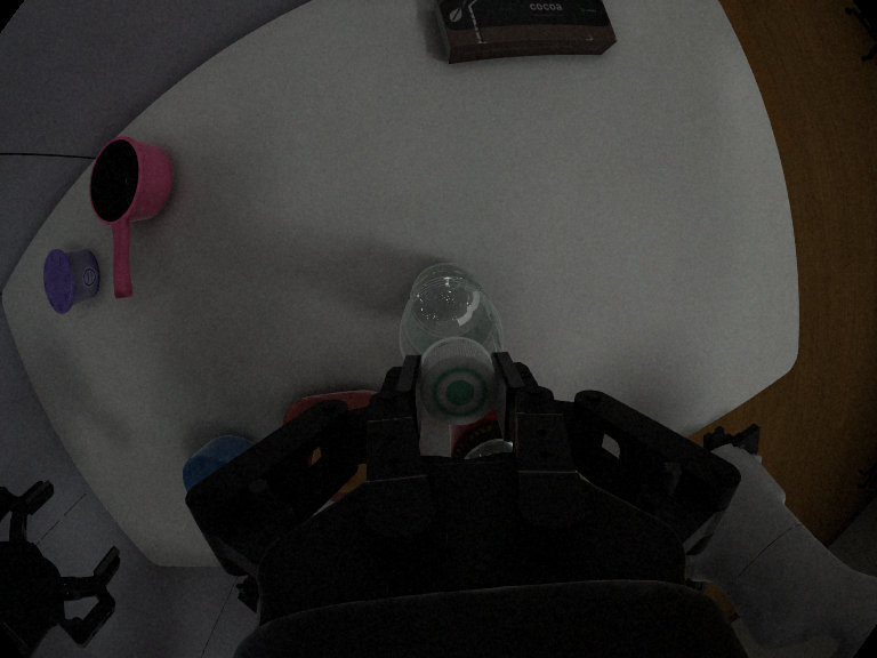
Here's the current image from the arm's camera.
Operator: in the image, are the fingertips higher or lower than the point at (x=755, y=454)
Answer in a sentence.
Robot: In the image, the fingertips appear higher than the point at (x=755, y=454).
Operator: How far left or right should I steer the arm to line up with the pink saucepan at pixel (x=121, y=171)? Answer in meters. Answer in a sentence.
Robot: Measured sideways from the fingers, the position of the pink saucepan at pixel (x=121, y=171) is 0.351 m to the left.
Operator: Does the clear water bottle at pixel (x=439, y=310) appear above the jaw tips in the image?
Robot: Yes.
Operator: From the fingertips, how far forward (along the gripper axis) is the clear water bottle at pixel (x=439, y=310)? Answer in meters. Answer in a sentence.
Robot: Counting only the direction the gripper points, the clear water bottle at pixel (x=439, y=310) is ahead of the jaw tips by 0.025 m.
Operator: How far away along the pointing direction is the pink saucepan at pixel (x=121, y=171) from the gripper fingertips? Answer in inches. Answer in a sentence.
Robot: To be level with the pink saucepan at pixel (x=121, y=171), the gripper must still advance 6.2 in.
